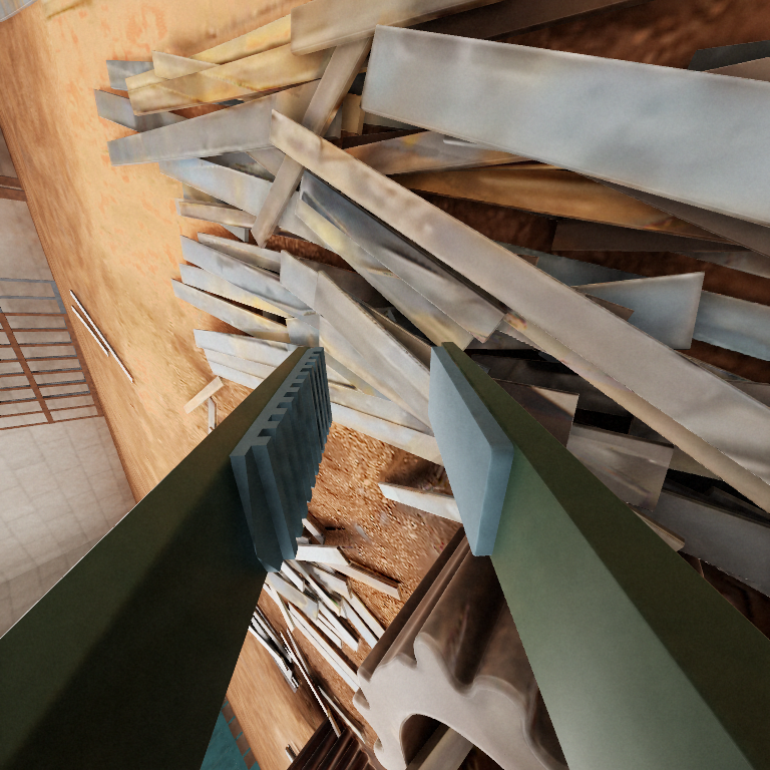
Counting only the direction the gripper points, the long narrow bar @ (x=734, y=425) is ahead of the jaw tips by 0.7 centimetres.
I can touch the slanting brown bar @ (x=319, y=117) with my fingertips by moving 3.8 centimetres left, 11.9 centimetres up and 17.5 centimetres forward.
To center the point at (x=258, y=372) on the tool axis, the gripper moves 15.7 centimetres left and 10.5 centimetres down.
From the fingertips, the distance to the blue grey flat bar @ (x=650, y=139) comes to 13.5 centimetres.
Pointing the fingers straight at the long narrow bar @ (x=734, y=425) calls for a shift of 13.0 centimetres right and 2.2 centimetres down.
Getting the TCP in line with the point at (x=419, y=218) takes 2.4 centimetres right and 5.3 centimetres up.
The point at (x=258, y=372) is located 32.6 centimetres from the end effector's fingertips.
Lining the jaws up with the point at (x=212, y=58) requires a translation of 15.2 centimetres left and 20.1 centimetres up.
